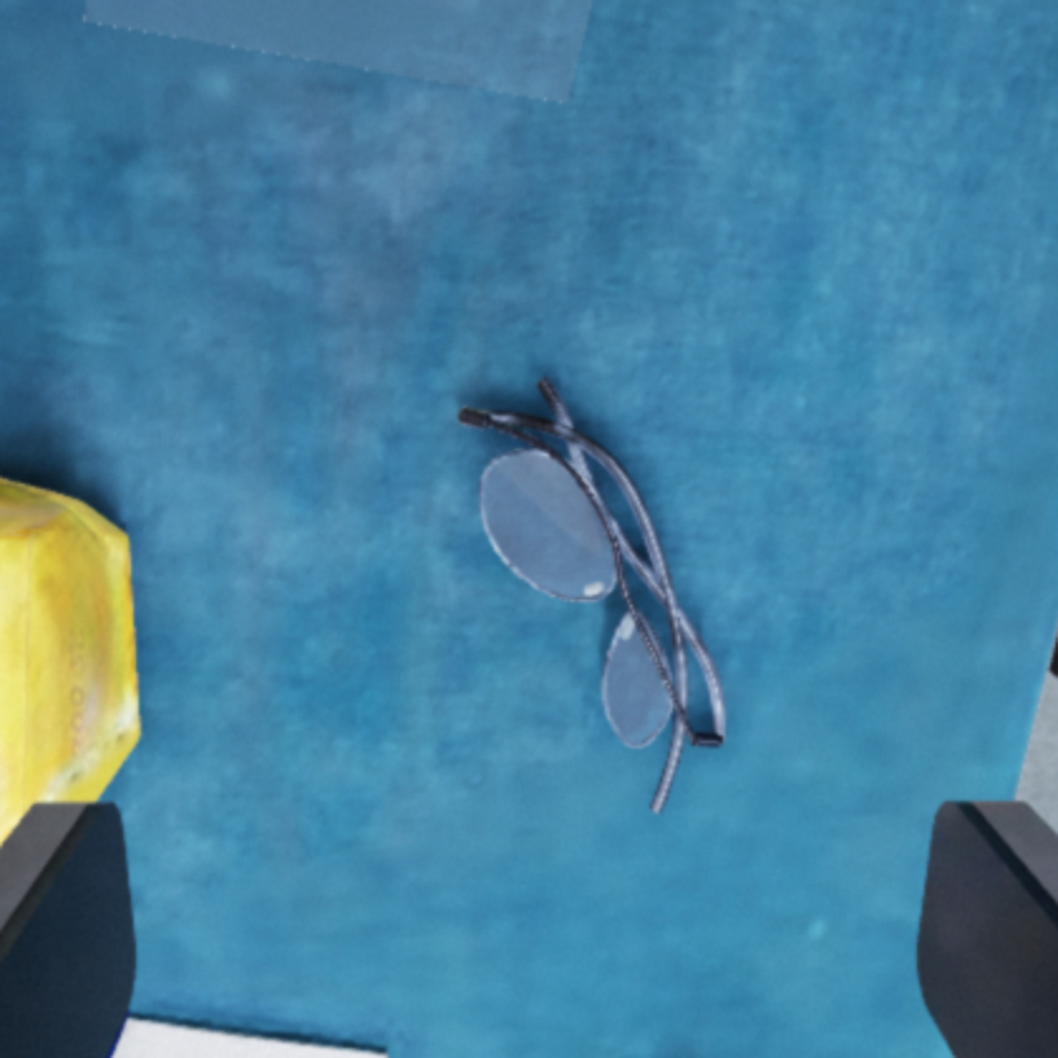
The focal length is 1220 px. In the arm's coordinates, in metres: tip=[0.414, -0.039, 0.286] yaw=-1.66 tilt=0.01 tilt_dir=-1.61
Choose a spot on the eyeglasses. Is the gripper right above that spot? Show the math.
Eyeglasses: pixel (535, 489)
Spot straight below the gripper: (491, 446)
Gap right in the picture: about 0.012 m
Gap up in the picture: about -0.009 m
Picture right, in the arm's axes = (cos(yaw), sin(yaw)) = (cos(-1.66), sin(-1.66)) = (-0.089, -0.996)
Picture up, in the arm's axes = (-sin(yaw), cos(yaw)) = (0.996, -0.089)
Move = gap right * picture right + gap up * picture up = 0.012 * (-0.089, -0.996) + (-0.009) * (0.996, -0.089) = (-0.010, -0.011) m
Target = tip + move = (0.414, -0.039) + (-0.010, -0.011) = (0.404, -0.050) m
Length of the move = sqrt((-0.010)^2 + (-0.011)^2) = 0.015 m
Lined up (within 0.02 m)? 0.015 < 0.02, so yes
